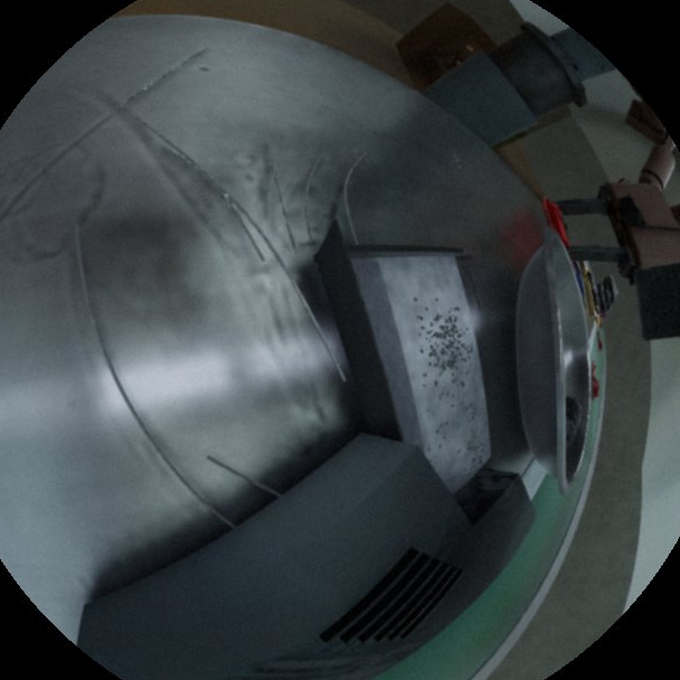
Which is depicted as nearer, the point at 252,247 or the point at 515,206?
the point at 252,247

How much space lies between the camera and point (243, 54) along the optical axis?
6.6 cm

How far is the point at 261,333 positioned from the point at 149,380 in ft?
0.093

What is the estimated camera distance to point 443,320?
99mm

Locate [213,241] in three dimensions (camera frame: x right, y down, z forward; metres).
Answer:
(-0.030, -0.024, 0.058)

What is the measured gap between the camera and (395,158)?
0.342 ft

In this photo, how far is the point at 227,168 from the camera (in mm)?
61

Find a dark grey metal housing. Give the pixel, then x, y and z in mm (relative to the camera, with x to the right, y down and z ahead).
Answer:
(341, 608), at (1, 61, 40)

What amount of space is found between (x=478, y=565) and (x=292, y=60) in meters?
0.236

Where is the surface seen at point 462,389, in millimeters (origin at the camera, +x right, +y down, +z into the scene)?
(50, 20, 102)

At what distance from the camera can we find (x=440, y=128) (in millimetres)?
145

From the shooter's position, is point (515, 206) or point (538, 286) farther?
point (515, 206)

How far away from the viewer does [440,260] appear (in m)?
0.104

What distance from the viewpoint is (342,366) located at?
0.074m

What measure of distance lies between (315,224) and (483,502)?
11.5 cm

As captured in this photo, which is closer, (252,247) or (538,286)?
(252,247)

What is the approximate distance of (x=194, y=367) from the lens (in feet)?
0.174

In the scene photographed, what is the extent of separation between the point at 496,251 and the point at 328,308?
138 mm
